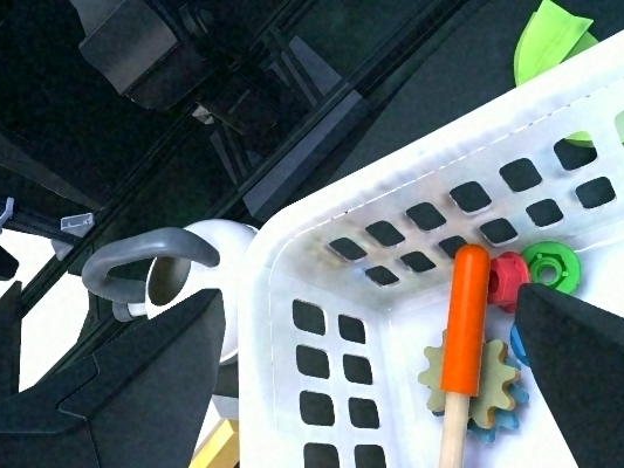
nearer to lens (the point at x=49, y=121 / the point at x=541, y=459) = The point at x=49, y=121.
range to the point at x=26, y=181 = 58 cm.
the point at x=5, y=78 depth from viewpoint = 18 cm.
the point at x=329, y=31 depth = 49 cm.
the point at x=5, y=78 to the point at x=541, y=459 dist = 29 cm.
measured distance the point at x=49, y=121 to the point at x=515, y=401 = 25 cm.
